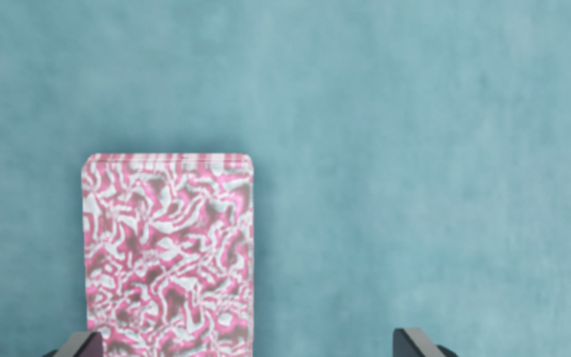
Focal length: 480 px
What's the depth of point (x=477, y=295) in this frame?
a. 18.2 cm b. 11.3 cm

a

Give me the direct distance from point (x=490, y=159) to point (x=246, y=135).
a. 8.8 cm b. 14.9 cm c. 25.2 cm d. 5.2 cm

a

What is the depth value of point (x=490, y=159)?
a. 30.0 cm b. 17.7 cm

b

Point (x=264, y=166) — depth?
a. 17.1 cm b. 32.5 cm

a

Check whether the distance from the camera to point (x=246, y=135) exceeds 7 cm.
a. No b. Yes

b

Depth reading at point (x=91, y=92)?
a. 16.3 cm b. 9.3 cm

a

